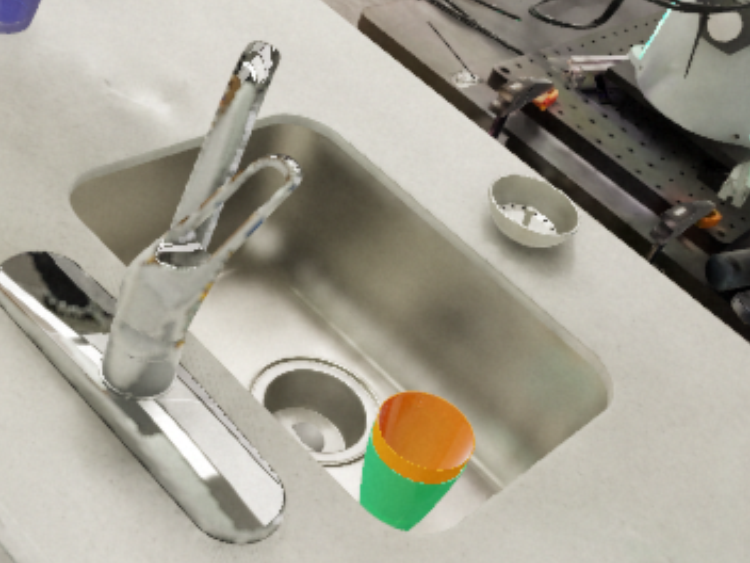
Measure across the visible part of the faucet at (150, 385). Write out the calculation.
Real size ≈ 5.7 cm
Edge pixels: (106, 425), (178, 361)
Size in the image = √((178 − 106)² + (425 − 361)²) = 96 px
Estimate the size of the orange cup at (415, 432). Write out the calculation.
Real size ≈ 7.8 cm
Edge pixels: (379, 408), (464, 465)
Size in the image = √((464 − 379)² + (465 − 408)²) = 102 px
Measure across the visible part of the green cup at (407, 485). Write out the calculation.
Real size ≈ 6.4 cm
Edge pixels: (362, 463), (438, 500)
Size in the image = √((438 − 362)² + (500 − 463)²) = 85 px
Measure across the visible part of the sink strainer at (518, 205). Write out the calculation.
Real size ≈ 8.1 cm
Edge pixels: (488, 190), (575, 233)
Size in the image = √((575 − 488)² + (233 − 190)²) = 97 px
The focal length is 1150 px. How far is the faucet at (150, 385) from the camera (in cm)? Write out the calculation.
Distance from the camera = focal length × real size / size in the image = 1150 × 5.7 / 96 = 68.3 cm
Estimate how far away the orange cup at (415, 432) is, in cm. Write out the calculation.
Distance from the camera = focal length × real size / size in the image = 1150 × 7.8 / 102 = 87.9 cm
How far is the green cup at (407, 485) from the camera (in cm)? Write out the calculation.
Distance from the camera = focal length × real size / size in the image = 1150 × 6.4 / 85 = 86.6 cm
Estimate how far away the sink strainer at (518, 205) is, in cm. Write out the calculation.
Distance from the camera = focal length × real size / size in the image = 1150 × 8.1 / 97 = 96.0 cm
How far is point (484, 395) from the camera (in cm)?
99.2
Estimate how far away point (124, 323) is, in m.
0.667
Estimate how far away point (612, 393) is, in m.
0.877
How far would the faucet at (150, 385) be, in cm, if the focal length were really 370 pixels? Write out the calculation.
Distance from the camera = focal length × real size / size in the image = 370 × 5.7 / 96 = 22.0 cm
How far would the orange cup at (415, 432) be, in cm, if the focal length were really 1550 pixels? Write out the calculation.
Distance from the camera = focal length × real size / size in the image = 1550 × 7.8 / 102 = 118.5 cm
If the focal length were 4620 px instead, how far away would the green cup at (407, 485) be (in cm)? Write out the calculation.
Distance from the camera = focal length × real size / size in the image = 4620 × 6.4 / 85 = 347.9 cm
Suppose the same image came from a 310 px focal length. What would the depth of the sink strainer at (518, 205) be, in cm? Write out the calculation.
Distance from the camera = focal length × real size / size in the image = 310 × 8.1 / 97 = 25.9 cm
